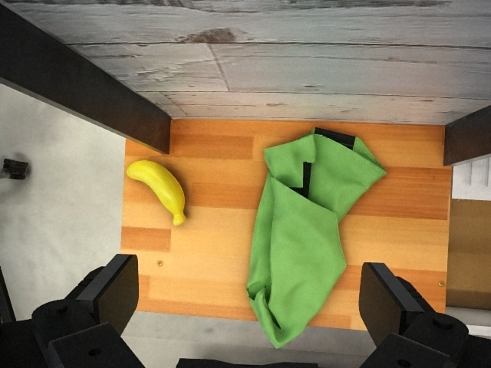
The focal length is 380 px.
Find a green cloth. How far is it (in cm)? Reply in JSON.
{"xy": [308, 172], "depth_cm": 43.2}
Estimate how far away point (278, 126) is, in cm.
45.8
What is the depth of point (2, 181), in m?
1.12
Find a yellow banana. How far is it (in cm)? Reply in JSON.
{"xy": [157, 177], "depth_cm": 44.0}
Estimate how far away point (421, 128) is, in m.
0.44
